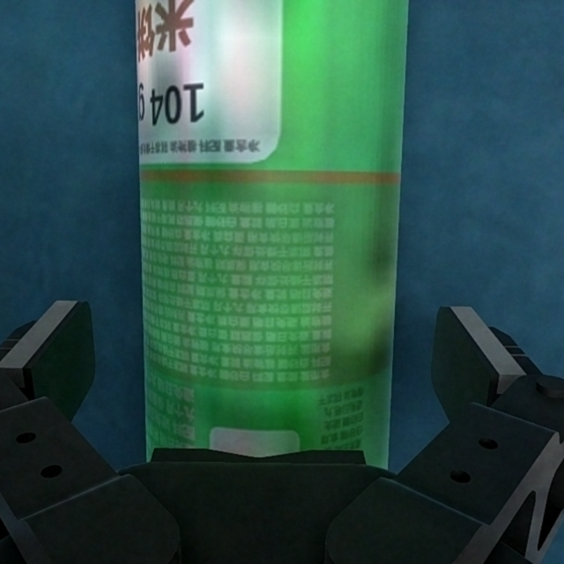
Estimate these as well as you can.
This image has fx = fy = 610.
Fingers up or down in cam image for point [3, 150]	up
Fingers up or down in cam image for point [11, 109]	up
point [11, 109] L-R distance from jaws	8 centimeters to the left
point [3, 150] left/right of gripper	left
